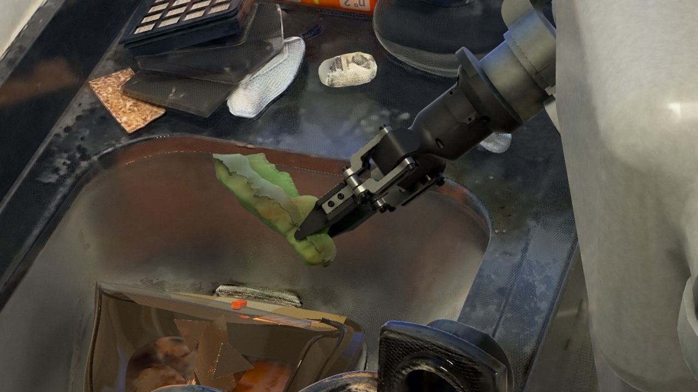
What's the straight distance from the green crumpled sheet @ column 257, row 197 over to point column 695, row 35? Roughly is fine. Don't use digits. Sixty-one centimetres.
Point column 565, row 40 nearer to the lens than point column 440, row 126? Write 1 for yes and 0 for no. 1
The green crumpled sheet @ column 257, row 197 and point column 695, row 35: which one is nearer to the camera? Point column 695, row 35.
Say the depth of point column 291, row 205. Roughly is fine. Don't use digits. One hundred sixty-six centimetres.
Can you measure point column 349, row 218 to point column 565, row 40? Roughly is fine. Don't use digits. Forty-three centimetres.
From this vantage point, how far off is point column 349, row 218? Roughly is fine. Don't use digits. One hundred sixty-eight centimetres.
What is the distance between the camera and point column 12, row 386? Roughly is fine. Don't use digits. One hundred seventy-eight centimetres.
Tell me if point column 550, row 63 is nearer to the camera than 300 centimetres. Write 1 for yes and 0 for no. 1
